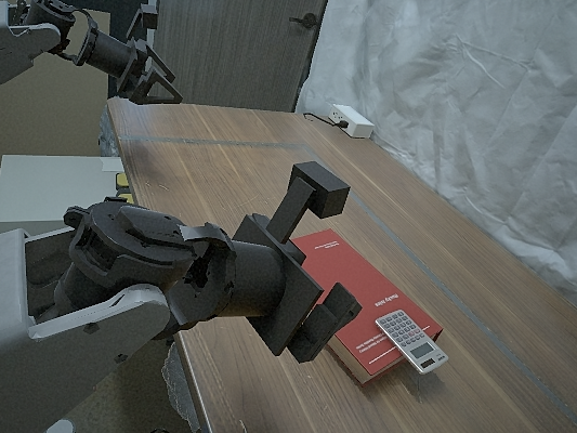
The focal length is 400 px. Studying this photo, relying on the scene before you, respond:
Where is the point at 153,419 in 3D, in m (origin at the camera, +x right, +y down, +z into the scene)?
(-0.422, 0.632, 1.238)

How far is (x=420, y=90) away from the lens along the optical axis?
1.074m

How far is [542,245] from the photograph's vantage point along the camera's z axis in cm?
84.9

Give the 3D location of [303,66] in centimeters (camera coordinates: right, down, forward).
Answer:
(9.0, -91.3, 246.2)

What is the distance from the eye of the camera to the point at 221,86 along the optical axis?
2.372 metres

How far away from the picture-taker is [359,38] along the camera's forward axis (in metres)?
1.272

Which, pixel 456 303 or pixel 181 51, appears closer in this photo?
pixel 456 303

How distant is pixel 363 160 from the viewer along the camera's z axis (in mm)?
1093

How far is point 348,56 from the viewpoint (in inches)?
51.96

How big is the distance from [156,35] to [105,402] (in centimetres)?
172.0

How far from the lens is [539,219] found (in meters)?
0.850

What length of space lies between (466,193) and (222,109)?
66.6cm

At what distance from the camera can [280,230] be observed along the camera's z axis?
1.000 ft

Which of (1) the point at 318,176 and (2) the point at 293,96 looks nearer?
(1) the point at 318,176

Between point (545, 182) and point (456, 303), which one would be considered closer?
point (456, 303)

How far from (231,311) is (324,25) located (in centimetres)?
127.9

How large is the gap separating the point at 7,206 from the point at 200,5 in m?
1.363
